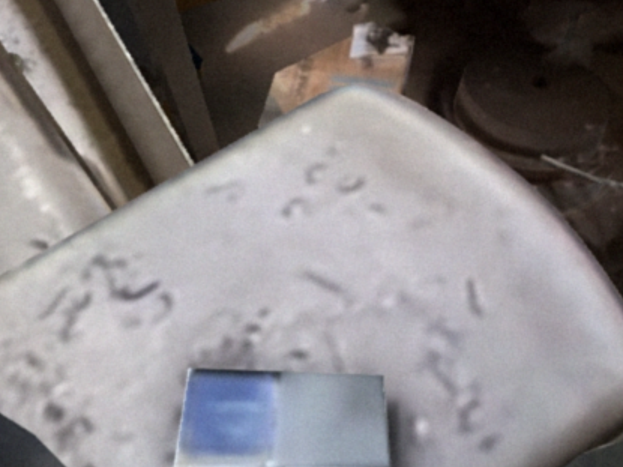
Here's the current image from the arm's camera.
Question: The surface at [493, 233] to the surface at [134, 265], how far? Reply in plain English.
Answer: The direct distance between the surface at [493, 233] and the surface at [134, 265] works out to 61 mm.

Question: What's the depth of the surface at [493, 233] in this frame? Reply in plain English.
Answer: The camera sees the surface at [493, 233] at a depth of 170 mm.

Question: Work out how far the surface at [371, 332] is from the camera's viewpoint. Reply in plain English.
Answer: Seen from the camera, the surface at [371, 332] lies at a depth of 160 mm.

